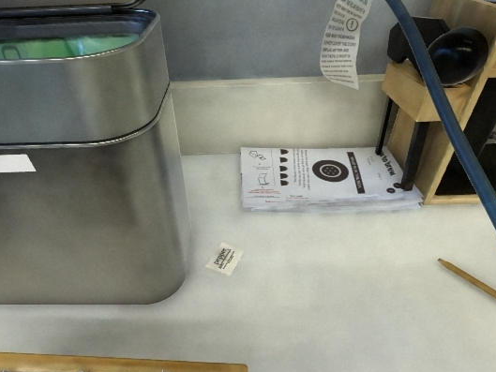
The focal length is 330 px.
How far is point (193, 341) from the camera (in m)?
0.272
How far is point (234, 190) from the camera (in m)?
0.421
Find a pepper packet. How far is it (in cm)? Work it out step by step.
Position in the image: (226, 256)
Opposite edges: (214, 252), (236, 264)
Span in pixels = √((236 - 214)² + (264 - 252)²) = 25 px
Actual span ≈ 2.6 cm
Depth = focal length · actual span / span in pixels = 330 · 2.6 / 25 = 34.3 cm
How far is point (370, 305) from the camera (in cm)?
29.0
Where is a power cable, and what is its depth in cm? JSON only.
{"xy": [488, 194], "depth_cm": 19.2}
